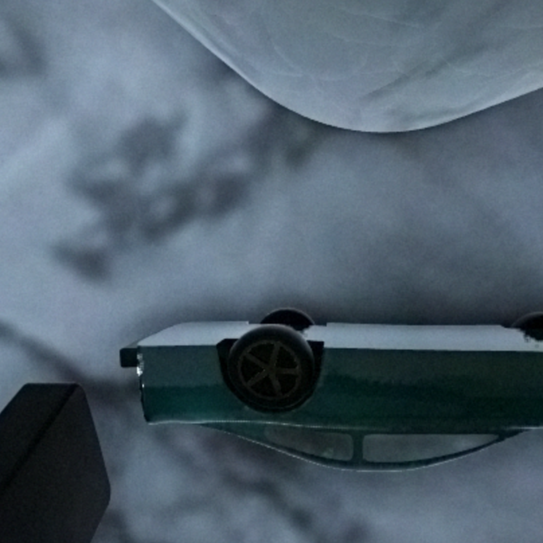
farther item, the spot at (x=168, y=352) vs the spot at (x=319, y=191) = the spot at (x=319, y=191)
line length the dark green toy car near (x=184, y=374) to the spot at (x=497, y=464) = 56 millimetres
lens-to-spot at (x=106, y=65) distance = 94 millimetres
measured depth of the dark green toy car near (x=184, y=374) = 67 millimetres
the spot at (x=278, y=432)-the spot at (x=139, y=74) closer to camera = the spot at (x=278, y=432)
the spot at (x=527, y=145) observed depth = 86 millimetres
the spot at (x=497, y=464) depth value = 89 millimetres
